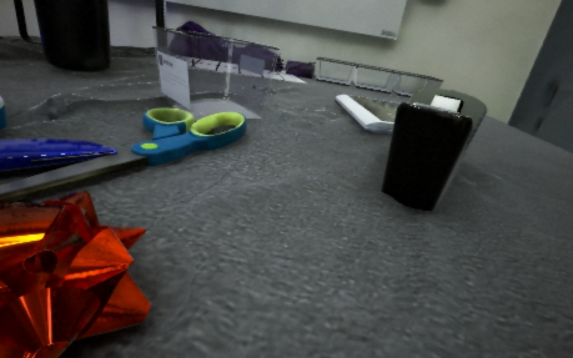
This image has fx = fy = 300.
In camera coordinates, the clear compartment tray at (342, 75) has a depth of 77.6 centimeters.
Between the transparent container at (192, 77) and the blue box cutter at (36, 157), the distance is 14.2 centimeters.
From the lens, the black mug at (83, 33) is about 40.5 centimeters away.
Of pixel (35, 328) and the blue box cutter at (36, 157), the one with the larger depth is the blue box cutter at (36, 157).
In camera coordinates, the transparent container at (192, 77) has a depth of 27.3 centimeters.
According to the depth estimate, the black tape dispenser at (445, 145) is 16.6 centimeters from the camera.
